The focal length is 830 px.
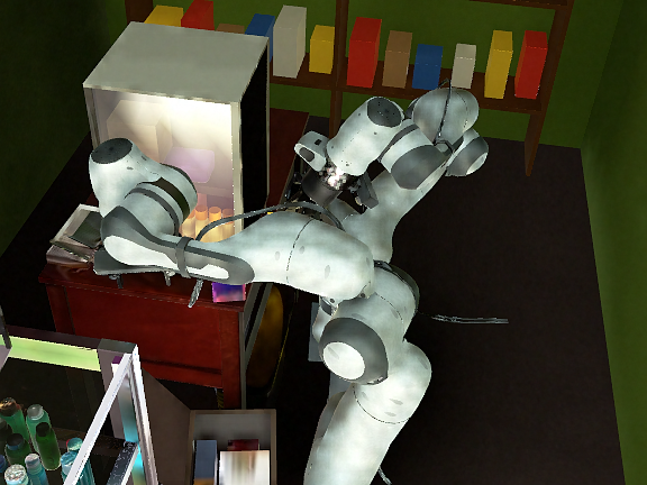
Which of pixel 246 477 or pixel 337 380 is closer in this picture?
pixel 246 477

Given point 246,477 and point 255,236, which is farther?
point 246,477

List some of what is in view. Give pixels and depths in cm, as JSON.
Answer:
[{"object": "blue carton", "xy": [207, 464], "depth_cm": 192.9}]

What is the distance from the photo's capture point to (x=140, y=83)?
161.8 cm

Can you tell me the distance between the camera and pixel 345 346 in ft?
3.916

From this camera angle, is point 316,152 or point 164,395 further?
point 164,395

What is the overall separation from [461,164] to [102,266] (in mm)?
868

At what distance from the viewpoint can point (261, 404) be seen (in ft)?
7.188

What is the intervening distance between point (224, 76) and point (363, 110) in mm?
348

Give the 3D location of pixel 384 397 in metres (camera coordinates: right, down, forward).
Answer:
(0.095, 0.242, 1.287)

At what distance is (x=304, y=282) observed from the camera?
123.4 centimetres

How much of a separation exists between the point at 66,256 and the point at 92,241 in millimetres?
78

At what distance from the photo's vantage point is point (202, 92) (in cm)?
160.2

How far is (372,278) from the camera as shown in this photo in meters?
1.259

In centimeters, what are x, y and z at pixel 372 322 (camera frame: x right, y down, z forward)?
(7.2, 11.8, 121.4)

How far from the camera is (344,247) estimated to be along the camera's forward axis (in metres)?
1.219

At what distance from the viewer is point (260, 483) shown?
1.878m

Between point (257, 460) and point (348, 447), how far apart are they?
611 mm
